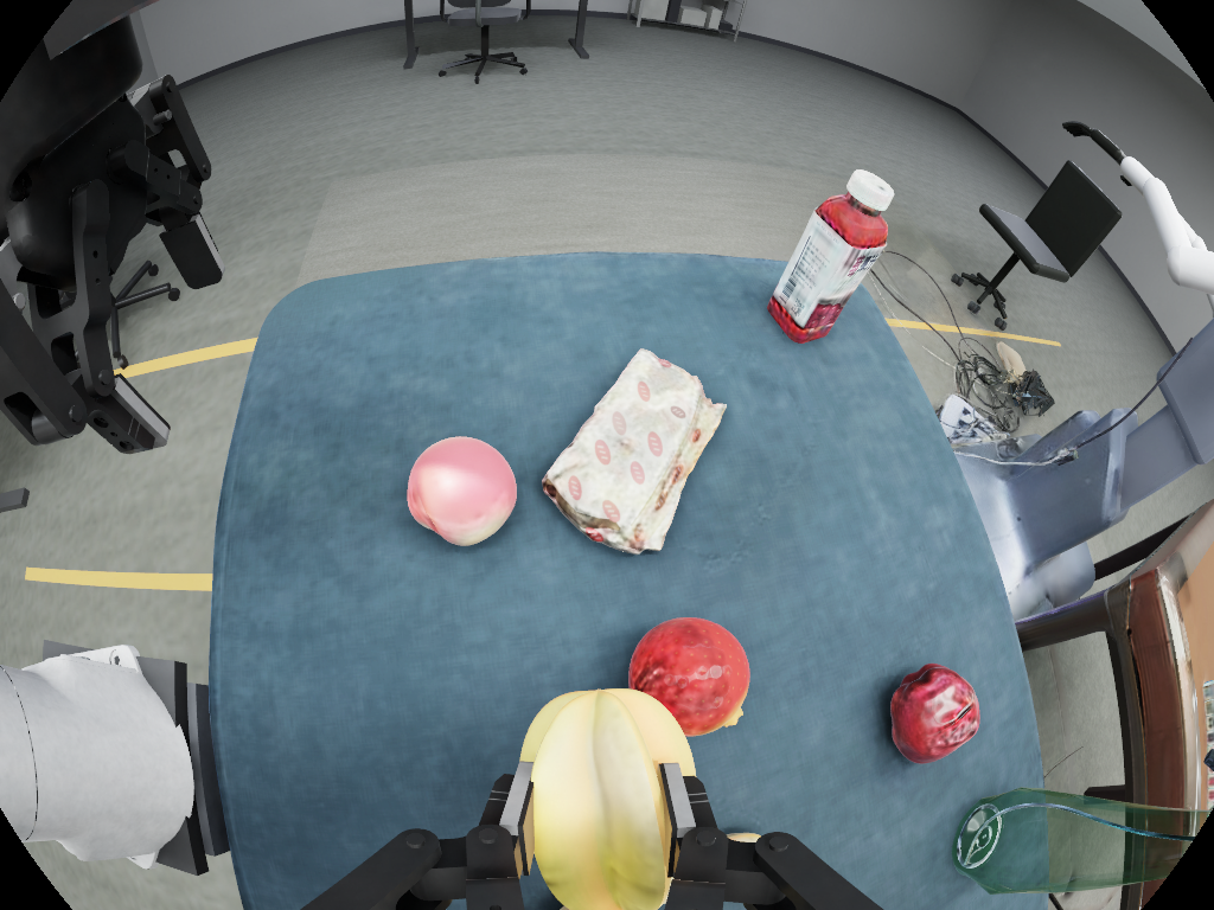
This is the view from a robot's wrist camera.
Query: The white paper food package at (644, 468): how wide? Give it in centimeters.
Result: 8.7 cm
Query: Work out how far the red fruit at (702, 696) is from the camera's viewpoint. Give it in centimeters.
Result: 23.3 cm
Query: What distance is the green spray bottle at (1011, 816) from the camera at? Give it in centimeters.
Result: 19.9 cm
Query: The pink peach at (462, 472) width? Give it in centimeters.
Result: 7.0 cm
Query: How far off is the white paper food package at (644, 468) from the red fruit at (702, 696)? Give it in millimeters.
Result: 159 mm
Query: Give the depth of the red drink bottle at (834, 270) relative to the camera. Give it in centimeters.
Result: 37.7 cm
